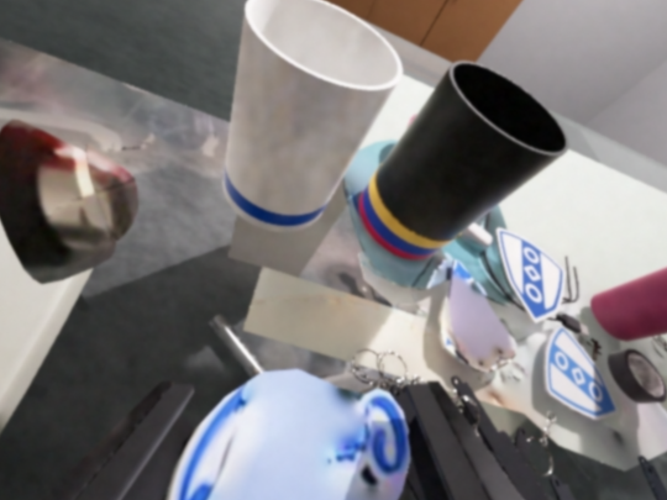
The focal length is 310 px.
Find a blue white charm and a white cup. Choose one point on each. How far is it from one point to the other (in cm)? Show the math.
Blue white charm: at (284, 489), depth ≈ 9.3 cm
White cup: at (309, 50), depth ≈ 24.1 cm
Difference in the image plane ≈ 21.6 cm
Depth difference = 24.1 - 9.3 = 14.8 cm
Total distance = sqrt(difference in the image plane^2 + depth difference^2) = sqrt(21.6^2 + 14.8^2) = 26.2 cm
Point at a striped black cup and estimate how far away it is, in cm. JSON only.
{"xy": [463, 163], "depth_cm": 21.4}
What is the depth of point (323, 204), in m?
0.268
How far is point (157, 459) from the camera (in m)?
0.091
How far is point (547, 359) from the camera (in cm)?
29.9
